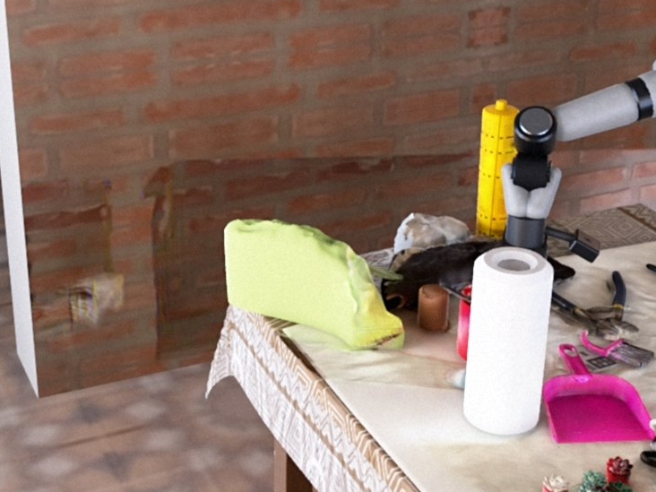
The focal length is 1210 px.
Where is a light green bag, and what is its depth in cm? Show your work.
Location: (347, 300)
Endpoints: (225, 250), (383, 304)
Size in the image = √((383 - 225)² + (304 - 250)²) = 167 px
Actual size ≈ 26.1 cm
Depth = focal length · actual size / size in the image = 1210 · 26.1 / 167 = 189.1 cm
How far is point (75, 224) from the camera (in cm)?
294.0
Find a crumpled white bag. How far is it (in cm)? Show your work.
Location: (427, 237)
Endpoints: (397, 234), (466, 226)
Size in the image = √((466 - 397)² + (234 - 226)²) = 69 px
Actual size ≈ 11.6 cm
Depth = focal length · actual size / size in the image = 1210 · 11.6 / 69 = 203.4 cm
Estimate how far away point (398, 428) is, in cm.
157.5
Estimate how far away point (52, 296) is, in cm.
298.5
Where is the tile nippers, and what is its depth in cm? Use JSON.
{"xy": [607, 317], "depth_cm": 181.8}
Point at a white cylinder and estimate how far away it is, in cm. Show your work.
Location: (510, 407)
Endpoints: (501, 434), (515, 247)
Size in the image = √((515 - 501)² + (434 - 247)²) = 188 px
Actual size ≈ 24.3 cm
Depth = focal length · actual size / size in the image = 1210 · 24.3 / 188 = 156.4 cm
